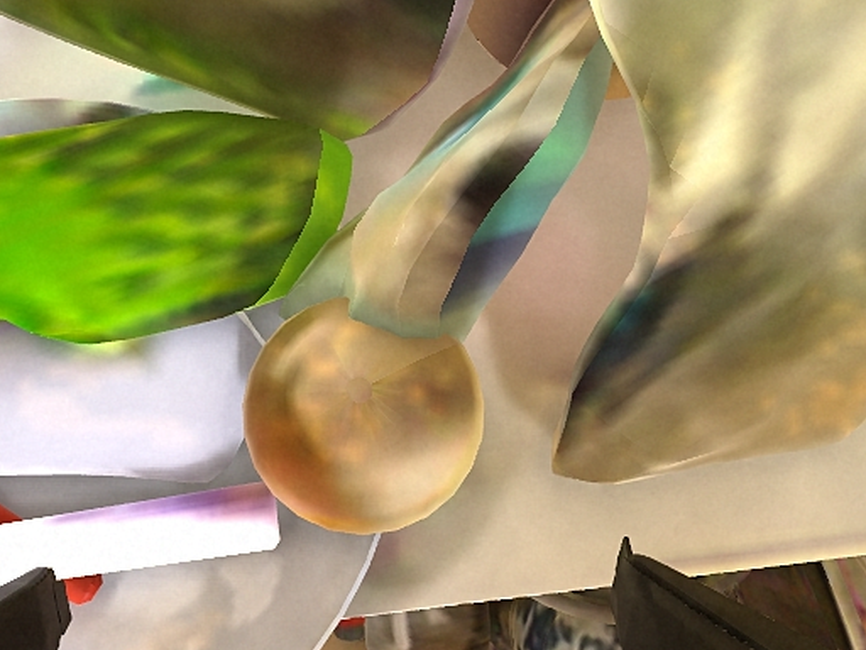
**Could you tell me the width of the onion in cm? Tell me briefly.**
Maybe 5.9 cm.

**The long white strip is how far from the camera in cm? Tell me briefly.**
The camera is 12.9 cm from the long white strip.

